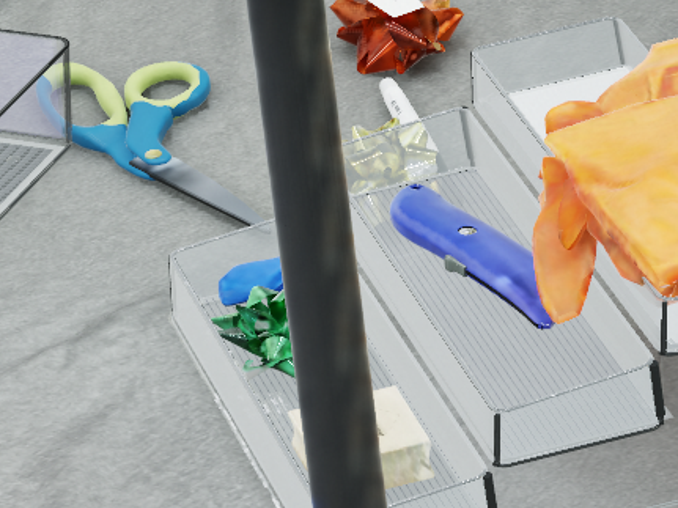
Do you think the point at (x=298, y=27) or the point at (x=637, y=104) is closer to the camera?
[a] the point at (x=298, y=27)
[b] the point at (x=637, y=104)
a
Quick one: depth of the point at (x=464, y=231)?
[a] 3.5 m
[b] 2.3 m
b
Depth-wise, the point at (x=288, y=7) or the point at (x=592, y=206): which comes first?
[a] the point at (x=592, y=206)
[b] the point at (x=288, y=7)
b
Along the viewing direction, how far away is the point at (x=73, y=425)?
[a] 7.2 m
[b] 4.0 m
[c] 1.3 m
[d] 2.3 m
d
